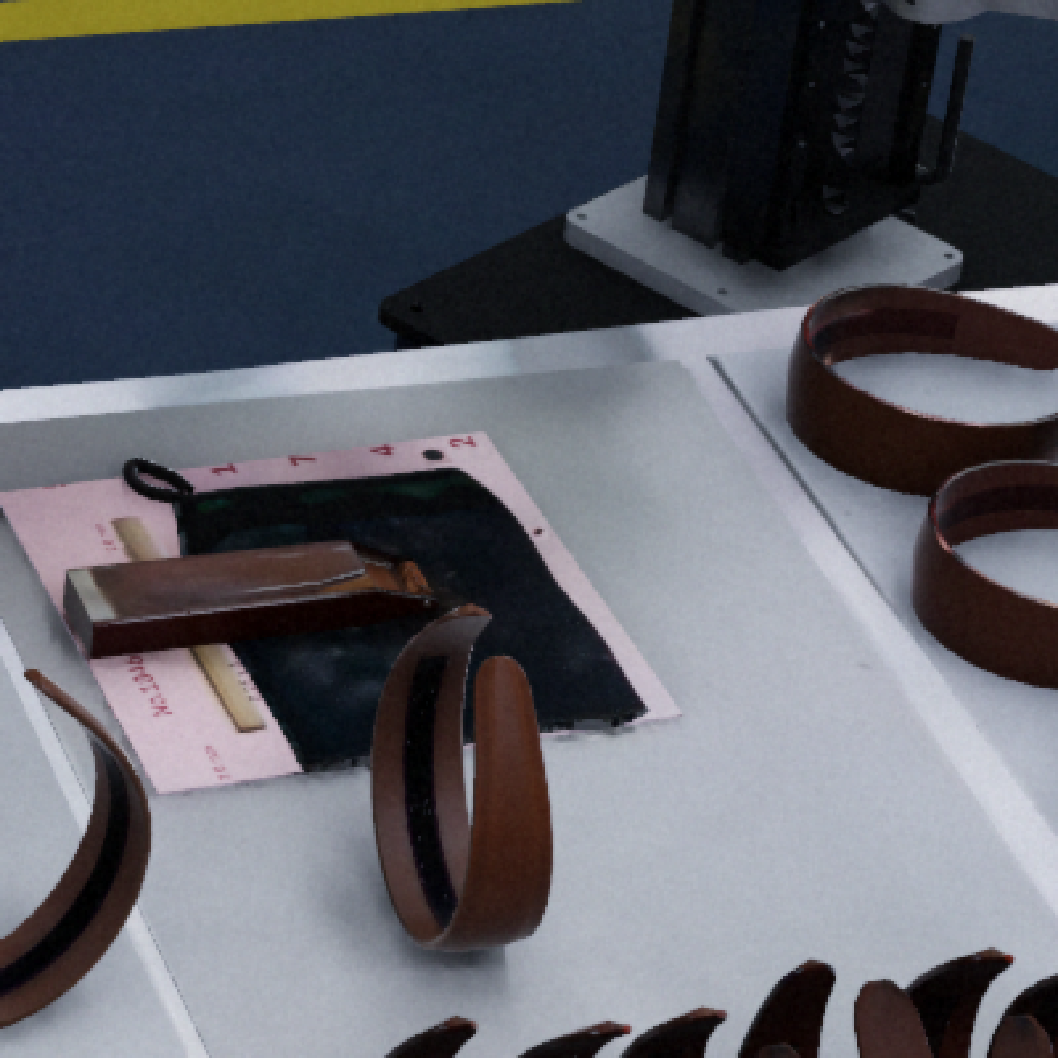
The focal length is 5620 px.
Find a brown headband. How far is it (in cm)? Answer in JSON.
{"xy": [427, 874], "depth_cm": 225.0}
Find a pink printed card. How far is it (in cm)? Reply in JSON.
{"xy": [175, 696], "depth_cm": 234.0}
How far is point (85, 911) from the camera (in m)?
2.163
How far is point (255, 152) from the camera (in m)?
4.229
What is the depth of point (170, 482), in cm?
247.2
